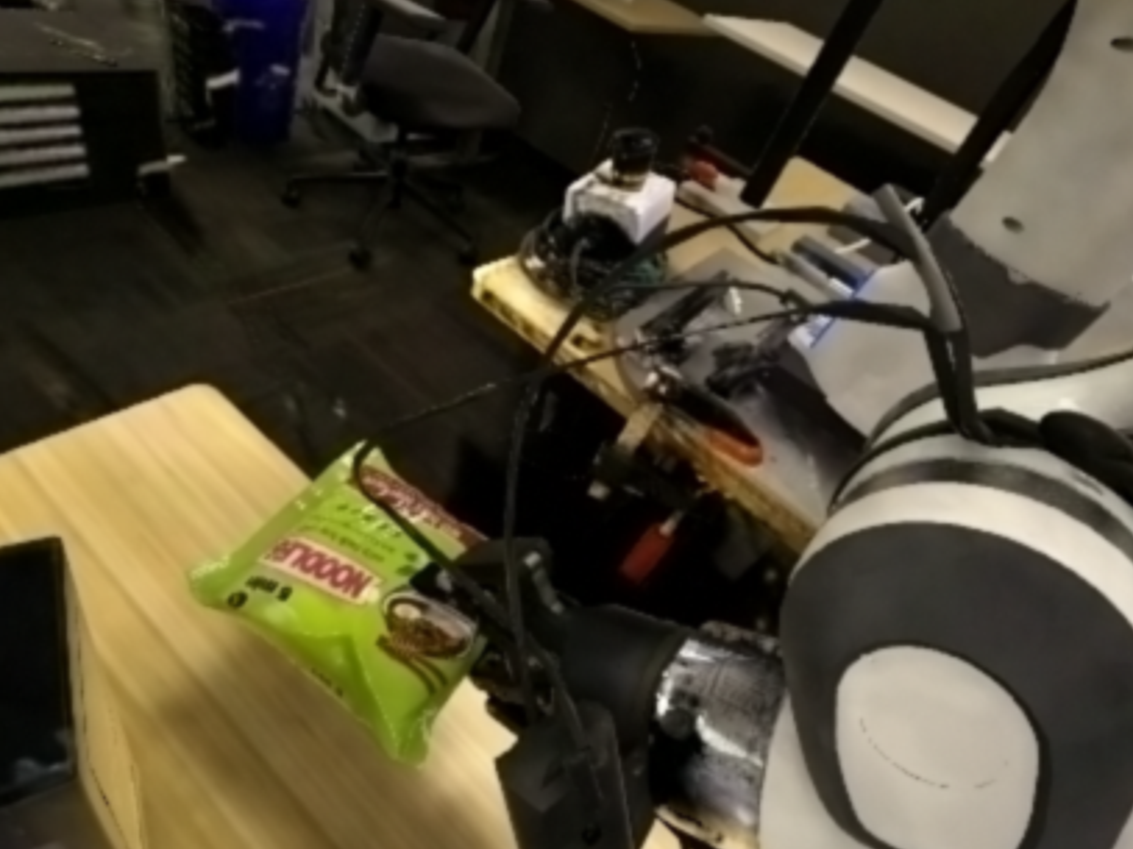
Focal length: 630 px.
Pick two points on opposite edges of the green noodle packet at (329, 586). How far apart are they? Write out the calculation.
Actual size: about 16.7 cm
Edge pixels: (275, 512), (431, 723)
Size in the image = sqrt((431 - 275)^2 + (723 - 512)^2) = 262 px
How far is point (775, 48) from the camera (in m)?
1.523
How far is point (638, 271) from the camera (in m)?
0.582
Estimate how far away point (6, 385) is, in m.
1.313
